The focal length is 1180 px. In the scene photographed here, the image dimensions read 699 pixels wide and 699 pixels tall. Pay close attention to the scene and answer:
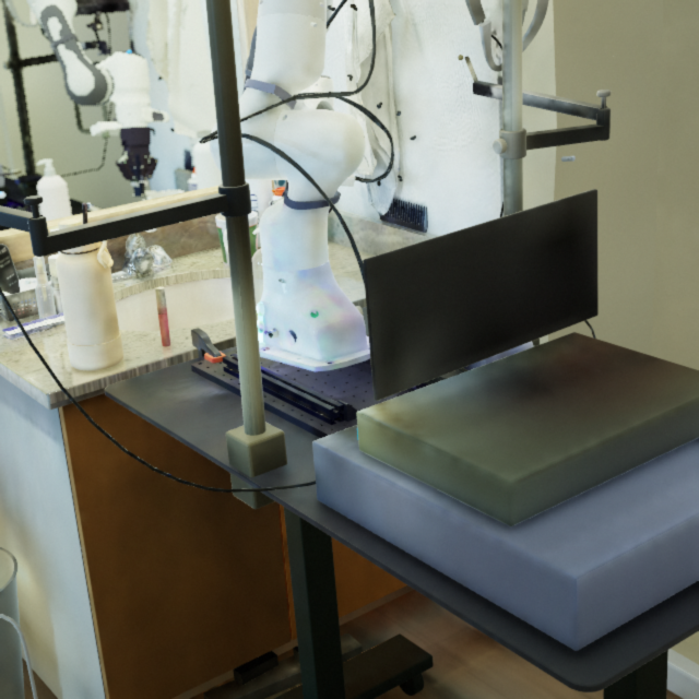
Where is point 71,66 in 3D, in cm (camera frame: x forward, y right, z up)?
(245.4, -57.9, 59.0)

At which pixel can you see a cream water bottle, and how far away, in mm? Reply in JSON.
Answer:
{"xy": [85, 287], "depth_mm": 2010}

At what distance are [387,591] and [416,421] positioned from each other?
4.139ft

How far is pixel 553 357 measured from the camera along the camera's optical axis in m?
1.63

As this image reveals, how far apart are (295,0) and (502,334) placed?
2.092ft

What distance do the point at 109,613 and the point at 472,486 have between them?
3.577ft

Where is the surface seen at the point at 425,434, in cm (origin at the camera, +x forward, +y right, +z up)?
(142.1, 9.1, -10.2)

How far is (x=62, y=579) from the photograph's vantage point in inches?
89.86

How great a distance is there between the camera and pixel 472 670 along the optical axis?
253.8cm

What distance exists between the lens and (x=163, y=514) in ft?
7.27

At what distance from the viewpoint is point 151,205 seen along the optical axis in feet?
8.63

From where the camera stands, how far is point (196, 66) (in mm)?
2627

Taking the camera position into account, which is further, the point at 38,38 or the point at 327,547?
the point at 38,38

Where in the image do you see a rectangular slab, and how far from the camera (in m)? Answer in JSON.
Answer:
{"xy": [521, 569], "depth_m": 1.270}

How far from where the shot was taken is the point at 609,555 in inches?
48.84

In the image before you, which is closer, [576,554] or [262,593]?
[576,554]

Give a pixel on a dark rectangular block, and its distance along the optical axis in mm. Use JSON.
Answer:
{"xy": [470, 424], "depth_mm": 1438}

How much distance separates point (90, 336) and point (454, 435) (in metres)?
0.86

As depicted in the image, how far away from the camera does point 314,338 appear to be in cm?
187.0

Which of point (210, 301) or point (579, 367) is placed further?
point (210, 301)
